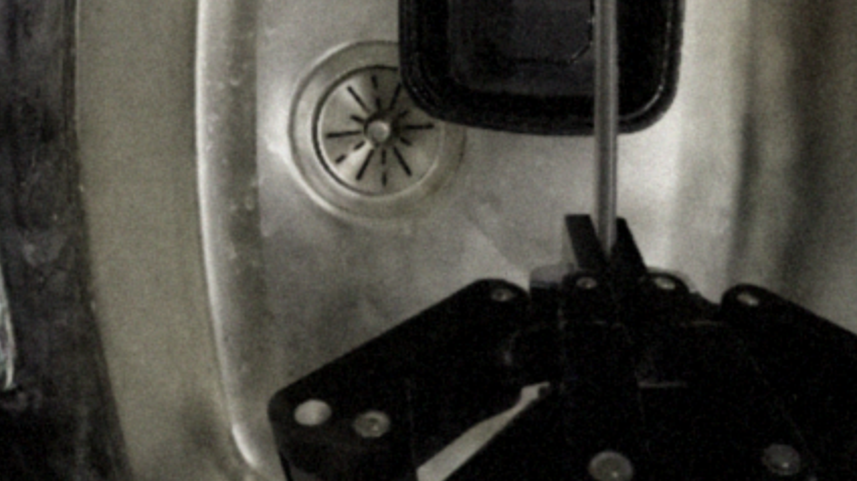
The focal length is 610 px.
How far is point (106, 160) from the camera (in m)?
0.281
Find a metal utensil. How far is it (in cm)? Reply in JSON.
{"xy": [605, 114], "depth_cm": 15.4}
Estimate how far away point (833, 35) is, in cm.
28.7
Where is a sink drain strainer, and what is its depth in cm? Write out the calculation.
Pixel: (381, 130)
Opposite edges: (336, 86), (415, 181)
Apparent size = √((415 − 336)² + (181 − 86)²) = 124 px
Physical size ≈ 8.2 cm
Depth = focal length × physical size / apparent size = 610 × 8.2 / 124 = 40.3 cm
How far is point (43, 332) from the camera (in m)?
0.268
